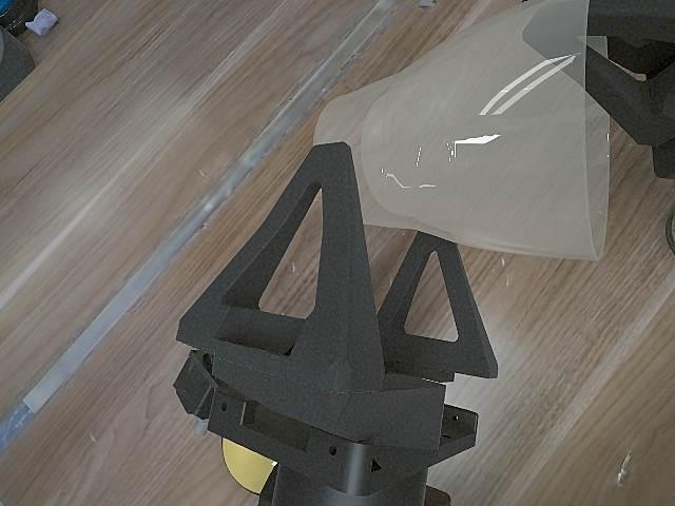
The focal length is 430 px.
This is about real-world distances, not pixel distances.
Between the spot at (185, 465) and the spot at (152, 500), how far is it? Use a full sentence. The straight-line distance between the spot at (152, 500) and the spot at (185, 465) is 37mm.
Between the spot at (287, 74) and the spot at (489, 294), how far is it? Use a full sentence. The straight-line distance between the spot at (489, 294) and the spot at (287, 74) is 291mm.
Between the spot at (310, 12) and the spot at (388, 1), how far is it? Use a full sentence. The straight-line distance between the spot at (388, 1) and the spot at (310, 12) is 82mm.
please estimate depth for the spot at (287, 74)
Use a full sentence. Judging by eye, the spot at (287, 74) is 433mm from the camera.
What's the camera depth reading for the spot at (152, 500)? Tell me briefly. The spot at (152, 500) sits 350mm from the camera.
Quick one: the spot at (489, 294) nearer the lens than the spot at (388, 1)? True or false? true
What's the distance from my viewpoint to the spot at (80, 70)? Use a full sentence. The range from the camera to the spot at (80, 70) is 463mm.
